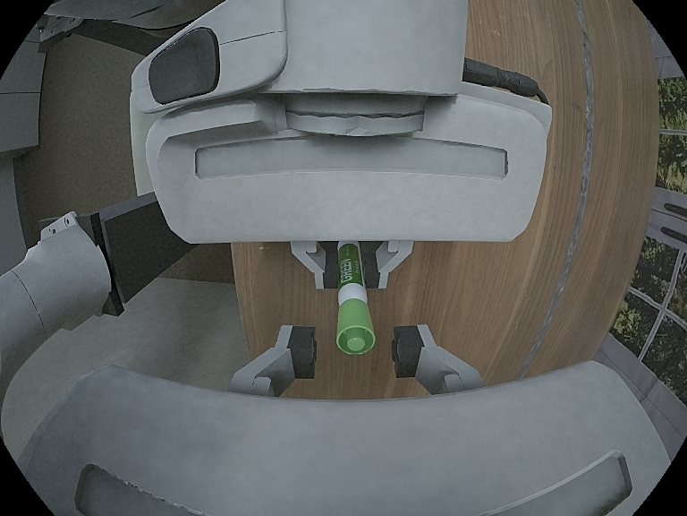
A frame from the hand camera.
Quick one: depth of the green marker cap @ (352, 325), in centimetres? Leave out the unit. 11.0
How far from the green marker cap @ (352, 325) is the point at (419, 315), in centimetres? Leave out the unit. 24.6
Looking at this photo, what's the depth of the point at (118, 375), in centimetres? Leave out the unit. 6.1
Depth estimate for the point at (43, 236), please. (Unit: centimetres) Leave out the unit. 26.2
